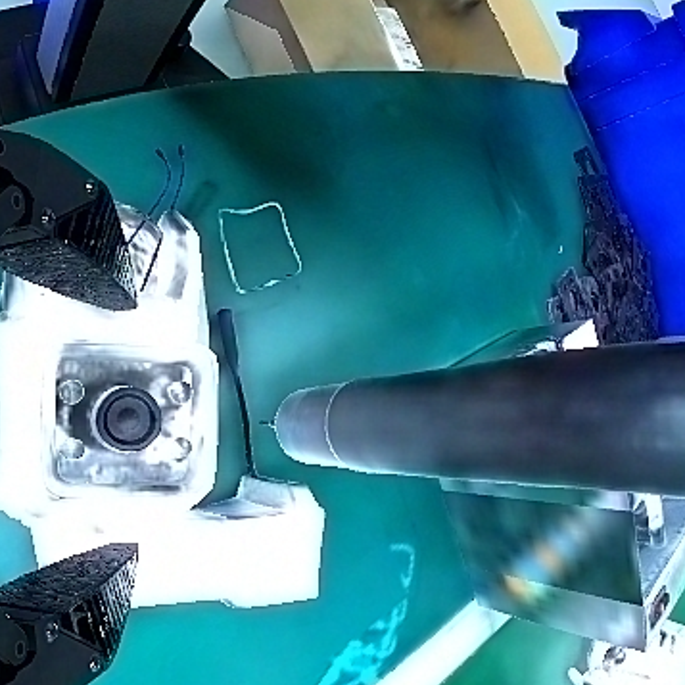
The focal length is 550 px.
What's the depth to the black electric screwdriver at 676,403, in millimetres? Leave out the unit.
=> 99
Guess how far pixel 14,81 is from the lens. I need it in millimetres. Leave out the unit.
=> 633
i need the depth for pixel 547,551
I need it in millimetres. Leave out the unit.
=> 324
